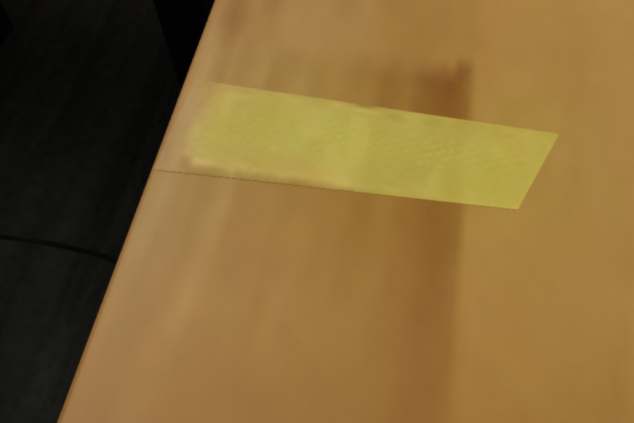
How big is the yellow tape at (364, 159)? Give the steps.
Real span ≈ 8.8 cm
Edge pixels: (174, 124), (541, 165)
Span in pixels = √((541 - 174)² + (165 - 124)²) = 369 px
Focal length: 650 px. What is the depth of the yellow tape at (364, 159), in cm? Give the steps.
Depth = focal length × real span / span in pixels = 650 × 8.8 / 369 = 15.5 cm
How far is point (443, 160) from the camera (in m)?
0.152
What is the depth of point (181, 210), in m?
0.143
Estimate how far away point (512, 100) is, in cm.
16.3
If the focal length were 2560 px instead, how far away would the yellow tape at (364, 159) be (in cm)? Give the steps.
Depth = focal length × real span / span in pixels = 2560 × 8.8 / 369 = 61.1 cm
